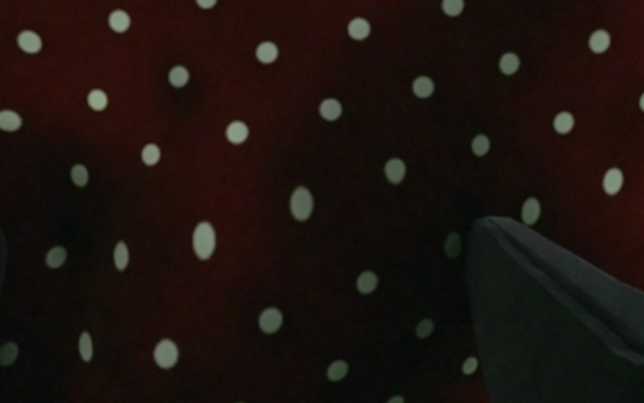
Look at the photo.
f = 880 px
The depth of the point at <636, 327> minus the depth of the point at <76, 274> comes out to -69 mm.
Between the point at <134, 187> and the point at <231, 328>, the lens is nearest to the point at <231, 328>.
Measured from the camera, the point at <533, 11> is 150 mm away.
